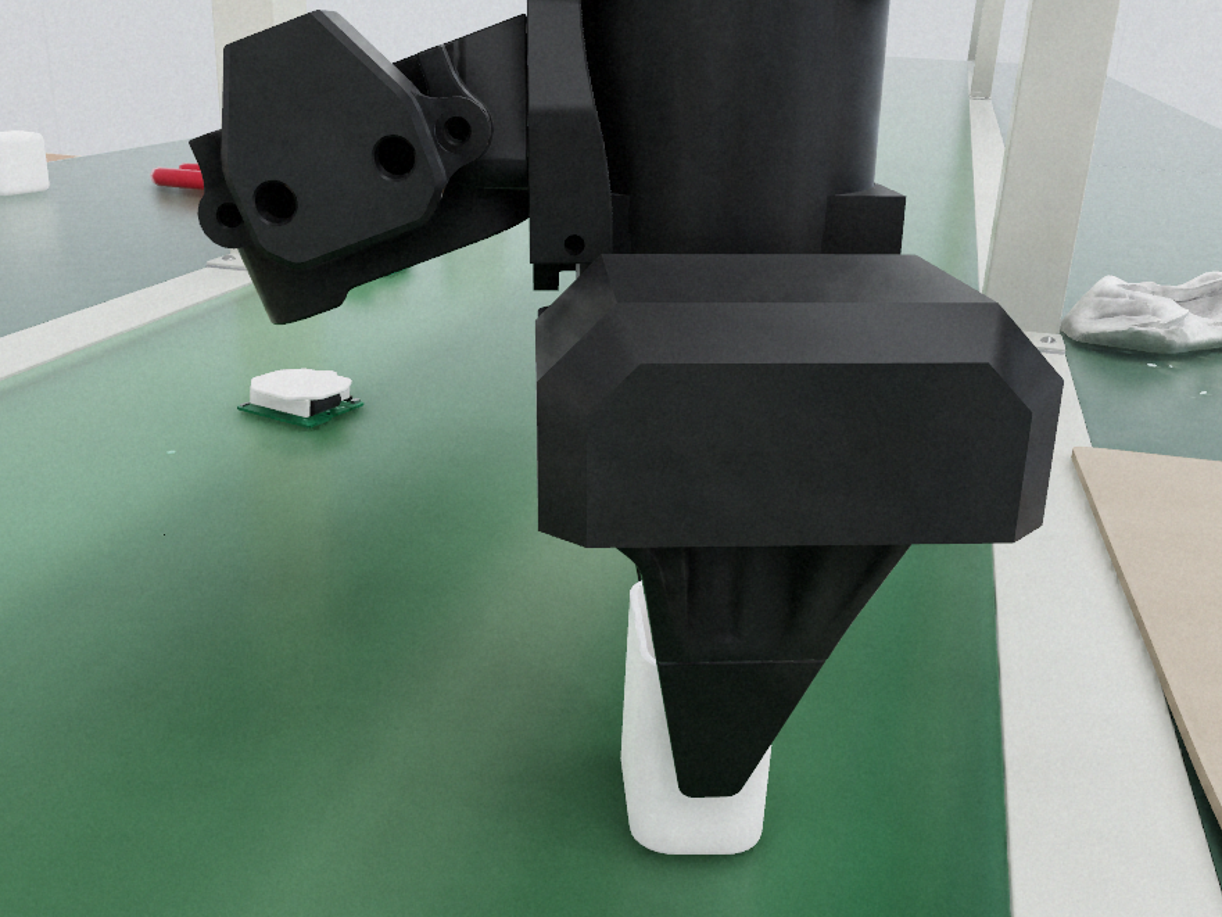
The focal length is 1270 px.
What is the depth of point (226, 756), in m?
0.280
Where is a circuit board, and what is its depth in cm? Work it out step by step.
Position in the image: (308, 396)
Edges: (249, 394), (363, 402)
Apparent size = sqrt((363 - 249)^2 + (402 - 394)^2) = 114 px
Actual size ≈ 4.4 cm
Depth = focal length * actual size / apparent size = 1270 * 4.4 / 114 = 49.0 cm
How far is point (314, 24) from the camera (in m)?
0.171
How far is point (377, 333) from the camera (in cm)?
62.2
